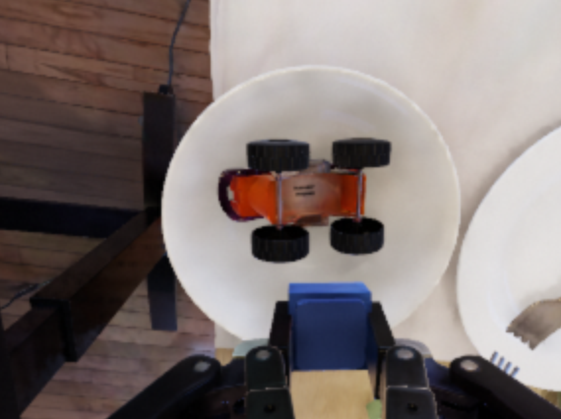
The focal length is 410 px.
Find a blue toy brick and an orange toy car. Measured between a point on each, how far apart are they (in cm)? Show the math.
Blue toy brick: pixel (319, 343), depth ≈ 15.5 cm
Orange toy car: pixel (298, 181), depth ≈ 20.3 cm
Gap in the image plane ≈ 7.1 cm
Depth gap = 20.3 - 15.5 = 4.8 cm
Distance = sqrt(gap in the image plane^2 + depth gap^2) = sqrt(7.1^2 + 4.8^2) = 8.6 cm
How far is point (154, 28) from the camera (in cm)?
98.2
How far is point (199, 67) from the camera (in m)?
1.018
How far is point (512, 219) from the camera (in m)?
0.229
